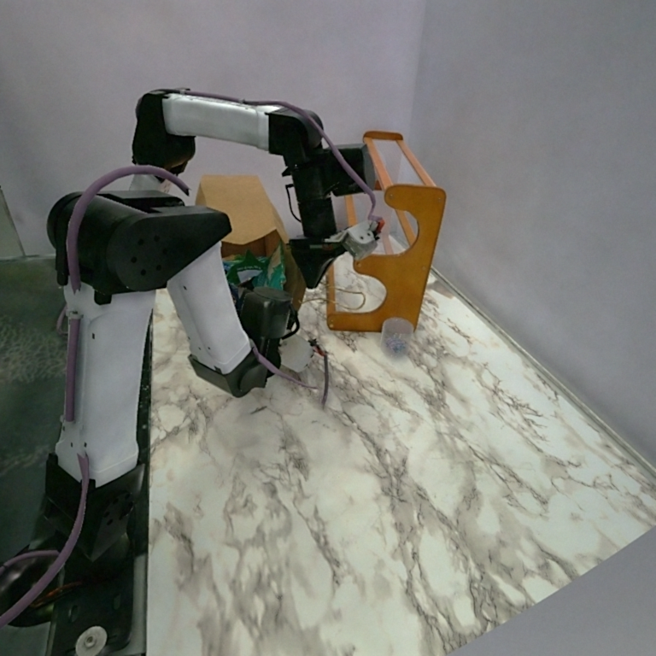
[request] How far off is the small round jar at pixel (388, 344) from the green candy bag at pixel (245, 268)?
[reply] 32.8 cm.
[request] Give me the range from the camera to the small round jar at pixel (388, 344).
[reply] 83.1 cm.
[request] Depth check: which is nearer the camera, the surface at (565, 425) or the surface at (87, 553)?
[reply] The surface at (87, 553).
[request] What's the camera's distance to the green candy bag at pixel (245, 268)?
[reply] 88.0 cm.
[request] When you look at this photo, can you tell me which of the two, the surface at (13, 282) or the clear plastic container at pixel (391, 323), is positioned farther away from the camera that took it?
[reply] The surface at (13, 282).
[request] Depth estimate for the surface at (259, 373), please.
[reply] 57.7 cm.
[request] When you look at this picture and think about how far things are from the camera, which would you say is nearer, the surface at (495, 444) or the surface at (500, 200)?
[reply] The surface at (495, 444).
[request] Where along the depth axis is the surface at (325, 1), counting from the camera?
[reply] 100.9 cm.
